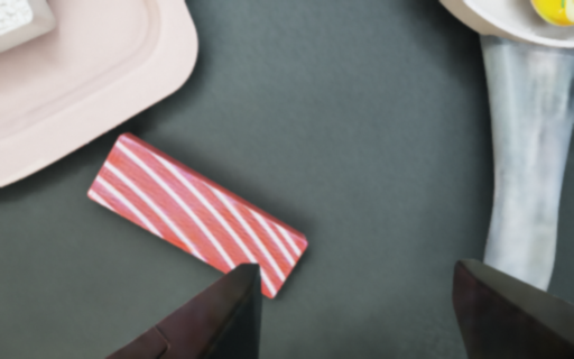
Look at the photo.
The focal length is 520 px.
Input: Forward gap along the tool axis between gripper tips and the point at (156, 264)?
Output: 2.9 inches
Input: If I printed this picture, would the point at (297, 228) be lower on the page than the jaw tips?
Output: no
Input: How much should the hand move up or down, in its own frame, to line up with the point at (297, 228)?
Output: down 0.9 inches
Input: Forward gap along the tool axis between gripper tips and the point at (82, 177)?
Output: 2.9 inches
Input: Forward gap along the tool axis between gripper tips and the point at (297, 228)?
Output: 3.2 inches
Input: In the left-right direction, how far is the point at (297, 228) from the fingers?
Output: left 0.5 inches
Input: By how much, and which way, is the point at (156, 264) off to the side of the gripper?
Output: left 2.6 inches
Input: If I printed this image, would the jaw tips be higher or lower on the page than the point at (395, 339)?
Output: higher
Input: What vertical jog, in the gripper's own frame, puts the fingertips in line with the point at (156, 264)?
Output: down 1.3 inches
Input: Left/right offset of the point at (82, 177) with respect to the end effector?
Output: left 3.6 inches
